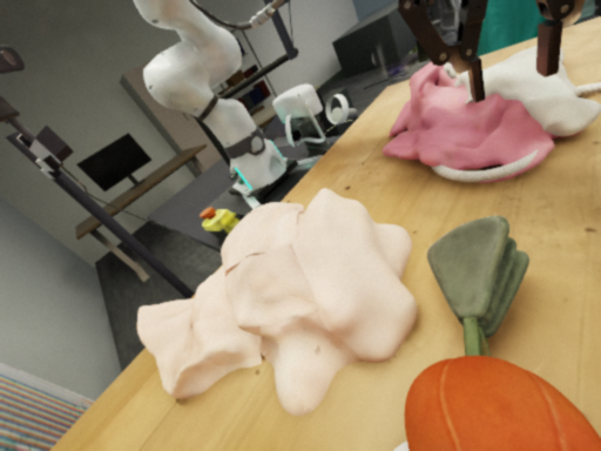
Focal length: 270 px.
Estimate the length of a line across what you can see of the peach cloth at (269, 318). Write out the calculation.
Actual size ≈ 31.9 cm
Opposite edges: (164, 389), (404, 229)
Size in the image = √((404 - 164)² + (389 - 229)²) = 288 px
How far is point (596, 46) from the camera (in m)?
0.436
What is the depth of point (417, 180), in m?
0.394
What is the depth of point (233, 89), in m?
1.001
